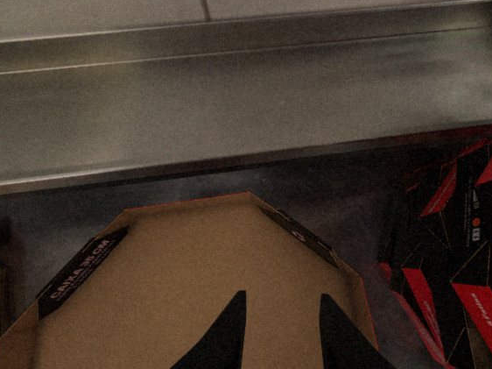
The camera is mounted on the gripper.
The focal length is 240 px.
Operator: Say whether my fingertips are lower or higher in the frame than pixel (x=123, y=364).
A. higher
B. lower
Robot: A.
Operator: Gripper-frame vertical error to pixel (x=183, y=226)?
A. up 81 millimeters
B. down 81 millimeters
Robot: B.
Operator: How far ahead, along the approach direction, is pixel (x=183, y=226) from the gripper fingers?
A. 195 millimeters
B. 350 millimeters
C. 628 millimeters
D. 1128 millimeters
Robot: A.
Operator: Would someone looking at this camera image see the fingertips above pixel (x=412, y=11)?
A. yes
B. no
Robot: B.
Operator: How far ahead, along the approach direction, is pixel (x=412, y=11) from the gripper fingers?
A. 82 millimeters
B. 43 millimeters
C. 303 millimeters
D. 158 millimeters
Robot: C.
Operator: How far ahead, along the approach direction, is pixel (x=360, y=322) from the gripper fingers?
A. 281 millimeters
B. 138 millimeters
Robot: B.
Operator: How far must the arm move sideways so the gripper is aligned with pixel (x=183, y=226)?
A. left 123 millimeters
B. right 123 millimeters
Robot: A.
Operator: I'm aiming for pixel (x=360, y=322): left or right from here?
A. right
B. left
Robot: A.
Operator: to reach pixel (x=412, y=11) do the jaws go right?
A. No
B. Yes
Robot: B.
